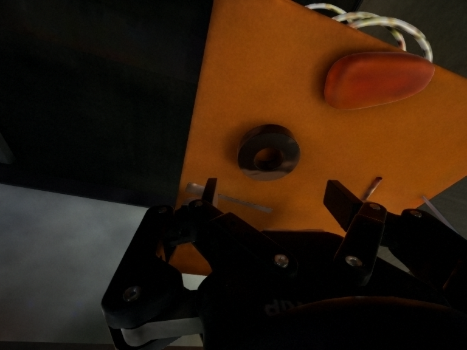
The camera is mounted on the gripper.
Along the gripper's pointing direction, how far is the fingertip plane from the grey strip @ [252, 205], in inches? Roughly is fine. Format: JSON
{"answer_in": 5}

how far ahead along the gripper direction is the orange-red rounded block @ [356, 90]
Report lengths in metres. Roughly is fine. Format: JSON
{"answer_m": 0.04}

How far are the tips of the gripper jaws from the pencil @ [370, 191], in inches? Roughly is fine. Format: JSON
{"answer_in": 9}

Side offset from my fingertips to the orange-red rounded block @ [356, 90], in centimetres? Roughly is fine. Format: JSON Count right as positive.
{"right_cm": 8}

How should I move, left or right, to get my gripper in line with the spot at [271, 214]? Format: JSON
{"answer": "right"}

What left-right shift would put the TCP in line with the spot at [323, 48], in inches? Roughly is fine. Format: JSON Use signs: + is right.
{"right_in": 2}

